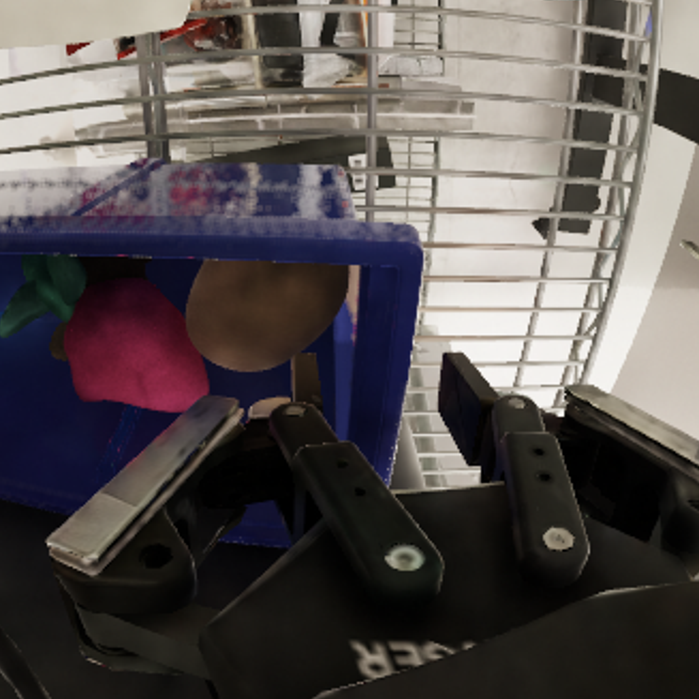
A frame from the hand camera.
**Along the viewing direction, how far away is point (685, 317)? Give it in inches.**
around 46.9 inches

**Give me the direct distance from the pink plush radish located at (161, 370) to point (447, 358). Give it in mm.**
around 129 millimeters

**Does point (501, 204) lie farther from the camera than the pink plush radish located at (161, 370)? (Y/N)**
Y

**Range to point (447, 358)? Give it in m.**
around 0.166 meters

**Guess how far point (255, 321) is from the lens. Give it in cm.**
around 18.2 centimeters

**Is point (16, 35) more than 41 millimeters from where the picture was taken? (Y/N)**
Y

